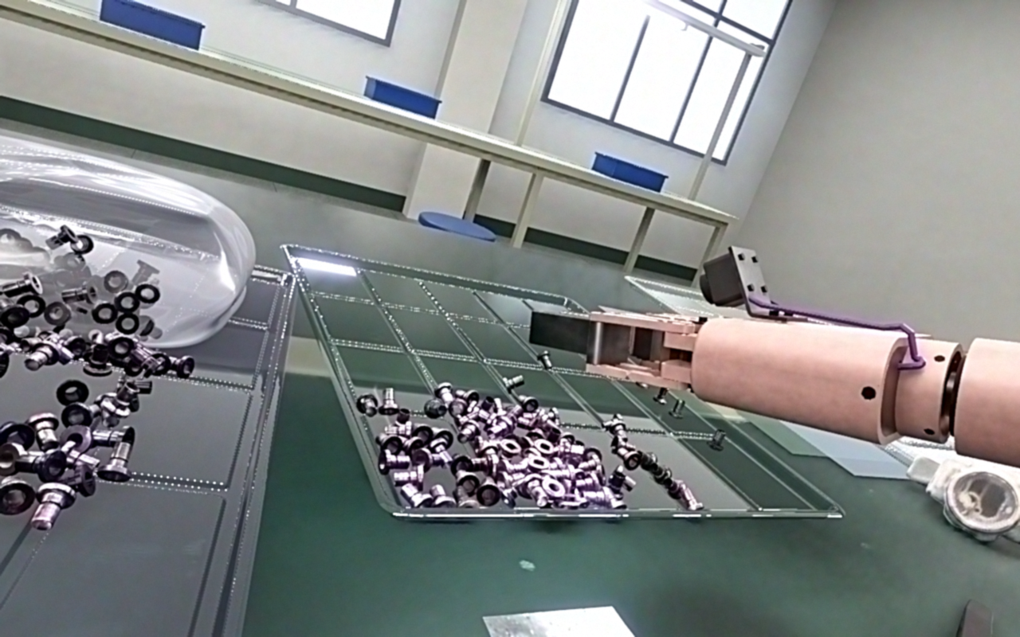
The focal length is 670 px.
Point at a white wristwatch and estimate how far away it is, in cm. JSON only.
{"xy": [976, 494], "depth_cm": 38.4}
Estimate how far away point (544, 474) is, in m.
0.270
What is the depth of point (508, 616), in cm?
20.6
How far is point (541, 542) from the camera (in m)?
0.248
